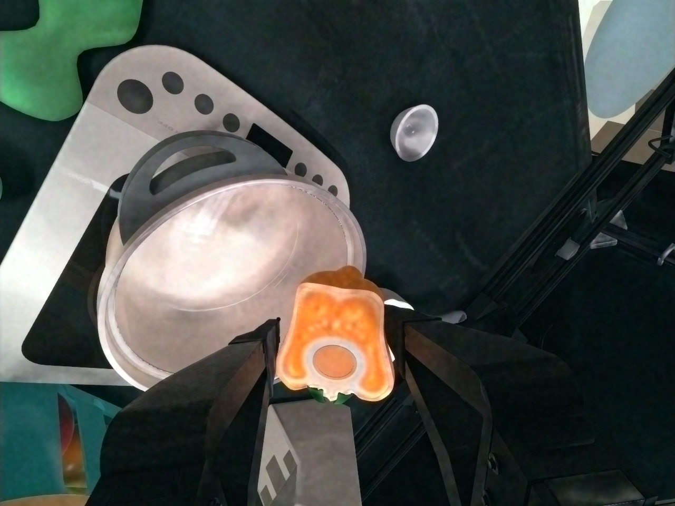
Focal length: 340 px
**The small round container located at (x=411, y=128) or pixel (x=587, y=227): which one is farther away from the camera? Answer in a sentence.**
Pixel (x=587, y=227) sits farther back.

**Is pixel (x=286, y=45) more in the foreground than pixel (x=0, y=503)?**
No

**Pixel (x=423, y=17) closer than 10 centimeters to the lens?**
No

